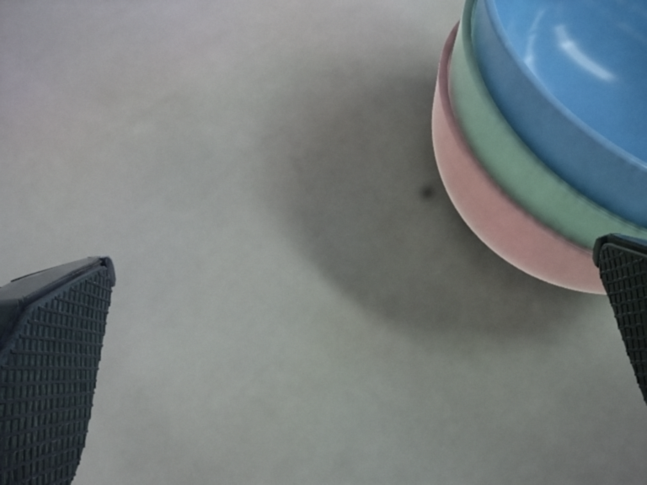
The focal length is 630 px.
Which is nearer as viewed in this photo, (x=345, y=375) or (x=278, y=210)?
(x=345, y=375)

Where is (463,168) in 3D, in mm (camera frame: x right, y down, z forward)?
(47, -24, 208)

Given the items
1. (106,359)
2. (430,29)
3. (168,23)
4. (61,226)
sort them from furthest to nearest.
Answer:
(430,29)
(168,23)
(61,226)
(106,359)

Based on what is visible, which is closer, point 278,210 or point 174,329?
point 174,329

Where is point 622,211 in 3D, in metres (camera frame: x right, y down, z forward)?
(0.084, -0.009, 0.176)

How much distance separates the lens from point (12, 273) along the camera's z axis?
0.711 feet

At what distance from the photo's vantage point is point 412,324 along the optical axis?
0.767 feet

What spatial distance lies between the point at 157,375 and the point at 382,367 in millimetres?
78

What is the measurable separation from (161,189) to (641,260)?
0.621 feet

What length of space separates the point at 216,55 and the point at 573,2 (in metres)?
0.151

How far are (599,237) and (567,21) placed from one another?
0.584 ft

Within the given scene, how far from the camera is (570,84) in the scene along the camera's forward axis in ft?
0.822

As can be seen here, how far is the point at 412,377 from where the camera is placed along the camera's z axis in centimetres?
22.4

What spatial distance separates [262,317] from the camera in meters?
0.225

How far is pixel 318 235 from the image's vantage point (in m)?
0.246

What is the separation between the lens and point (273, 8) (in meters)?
0.303

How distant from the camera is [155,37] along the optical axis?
0.281m
